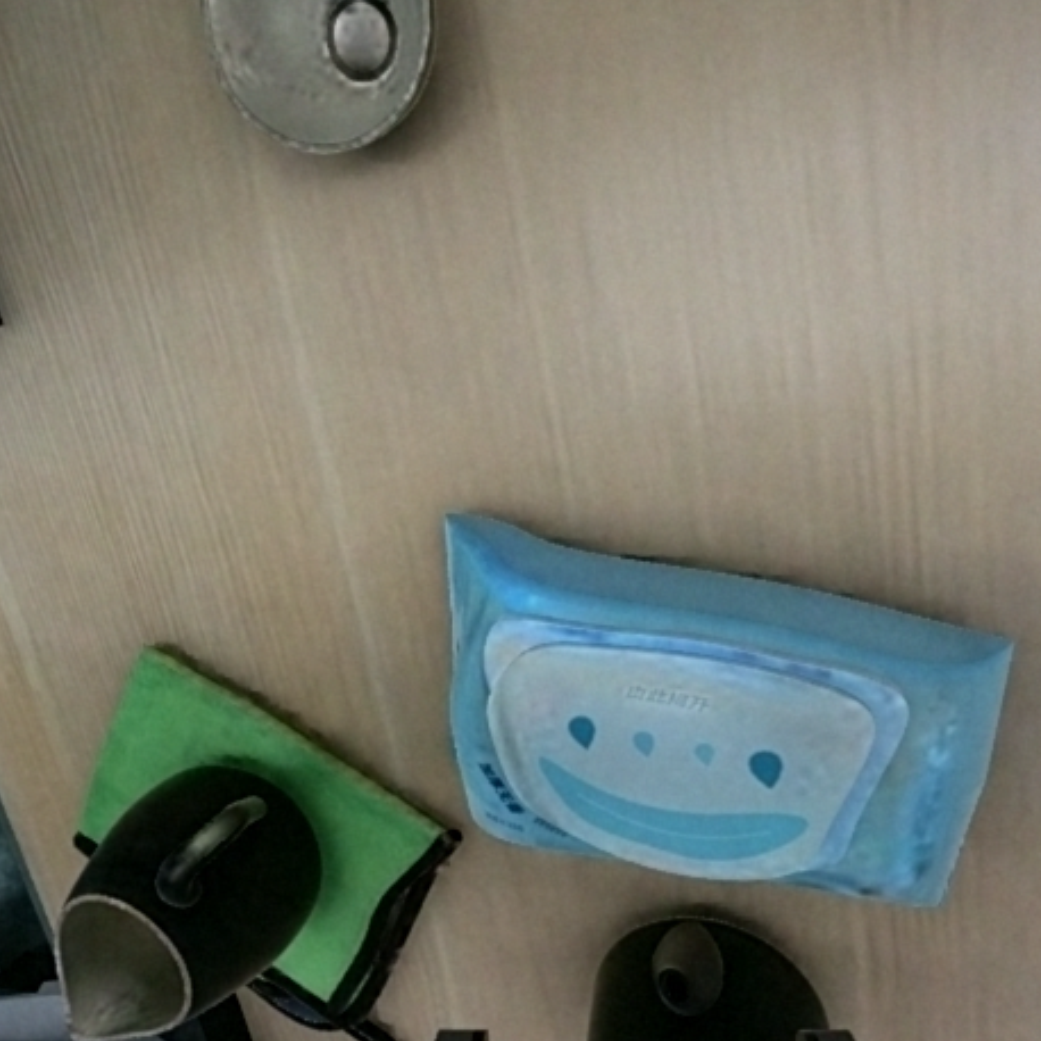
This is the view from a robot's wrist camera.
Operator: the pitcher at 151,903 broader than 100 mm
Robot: No.
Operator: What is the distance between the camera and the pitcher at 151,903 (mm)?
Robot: 270
